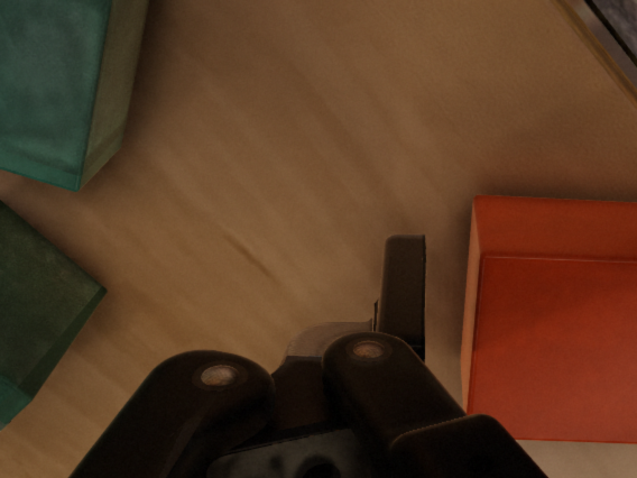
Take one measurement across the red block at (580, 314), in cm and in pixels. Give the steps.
True size ≈ 4.4 cm
Edges: (574, 441), (586, 199)
Apparent size = √((586 − 574)² + (441 − 199)²) = 242 px
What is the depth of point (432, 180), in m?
0.170
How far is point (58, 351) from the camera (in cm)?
15.7
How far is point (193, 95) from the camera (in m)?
0.162
